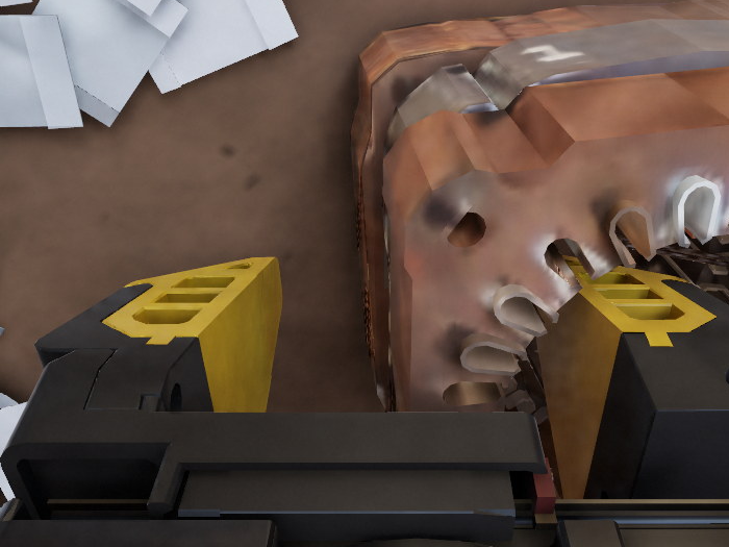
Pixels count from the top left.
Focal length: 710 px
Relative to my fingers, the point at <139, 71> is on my left.
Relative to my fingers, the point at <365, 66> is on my left.
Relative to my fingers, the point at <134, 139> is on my left.
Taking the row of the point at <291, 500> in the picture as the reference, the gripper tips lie above it.
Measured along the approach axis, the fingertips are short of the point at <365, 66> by 1.6 cm.
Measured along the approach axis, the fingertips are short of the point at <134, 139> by 1.7 cm.
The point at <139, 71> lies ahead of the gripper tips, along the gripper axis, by 1.4 cm.
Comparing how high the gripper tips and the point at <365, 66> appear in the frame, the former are lower.
